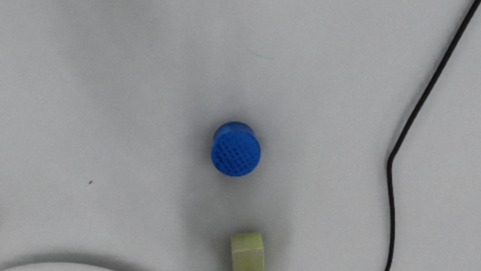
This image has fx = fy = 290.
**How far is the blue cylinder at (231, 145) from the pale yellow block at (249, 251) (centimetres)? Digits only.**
7.1

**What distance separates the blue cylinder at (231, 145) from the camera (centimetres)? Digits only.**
15.4

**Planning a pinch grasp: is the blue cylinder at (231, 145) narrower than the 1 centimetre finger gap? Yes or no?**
no

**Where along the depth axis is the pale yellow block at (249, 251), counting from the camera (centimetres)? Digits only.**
18.4

